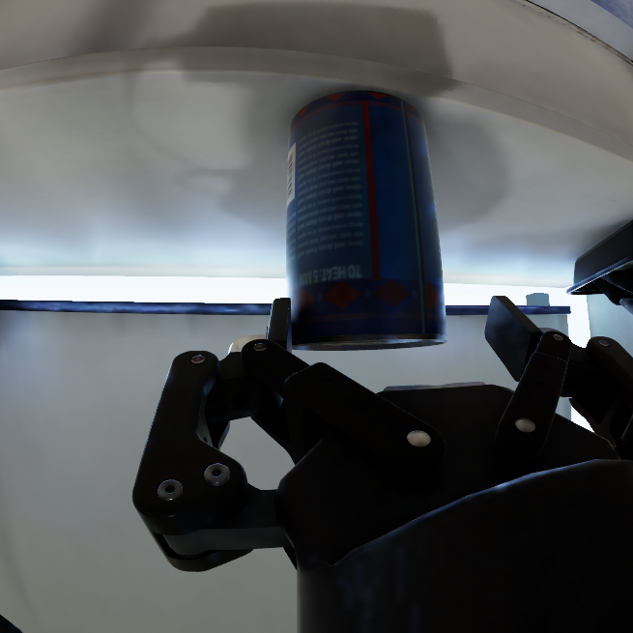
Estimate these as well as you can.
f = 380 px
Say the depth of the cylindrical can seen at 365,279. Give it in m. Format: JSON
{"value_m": 0.141}

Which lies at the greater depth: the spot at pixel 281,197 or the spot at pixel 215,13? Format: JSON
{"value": "spot at pixel 281,197"}

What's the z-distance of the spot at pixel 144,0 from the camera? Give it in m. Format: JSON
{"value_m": 0.158}

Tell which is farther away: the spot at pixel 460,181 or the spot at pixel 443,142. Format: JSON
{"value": "spot at pixel 460,181"}

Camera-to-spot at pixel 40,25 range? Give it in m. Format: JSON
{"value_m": 0.144}

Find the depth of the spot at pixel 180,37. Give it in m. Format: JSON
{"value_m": 0.158}

